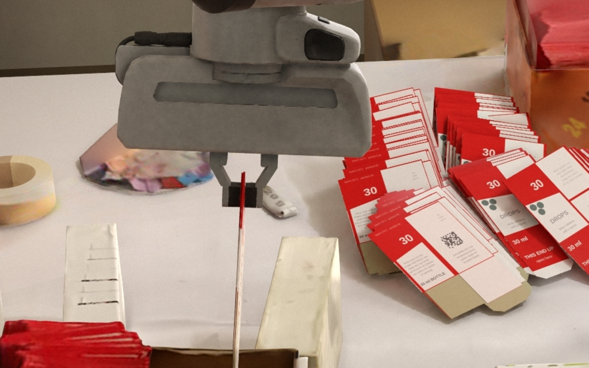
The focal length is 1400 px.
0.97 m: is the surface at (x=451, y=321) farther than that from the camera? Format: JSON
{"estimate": true}
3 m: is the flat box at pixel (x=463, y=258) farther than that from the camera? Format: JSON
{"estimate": false}
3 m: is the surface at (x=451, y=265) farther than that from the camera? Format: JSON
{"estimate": false}
